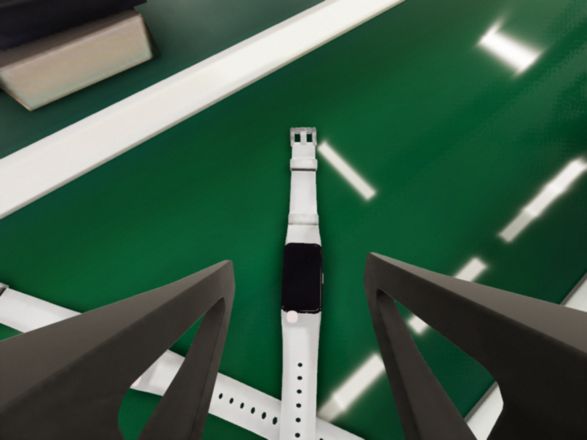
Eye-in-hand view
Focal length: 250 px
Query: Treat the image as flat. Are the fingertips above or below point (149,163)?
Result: Below.
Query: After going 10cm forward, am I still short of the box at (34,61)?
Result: Yes.
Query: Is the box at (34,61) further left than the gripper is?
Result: Yes.
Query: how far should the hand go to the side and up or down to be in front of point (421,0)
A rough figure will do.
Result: 14cm to the right, 17cm up.
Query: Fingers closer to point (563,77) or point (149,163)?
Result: Point (149,163).
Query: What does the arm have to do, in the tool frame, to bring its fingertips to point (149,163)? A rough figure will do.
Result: 11cm to the left, 2cm up, 11cm forward.
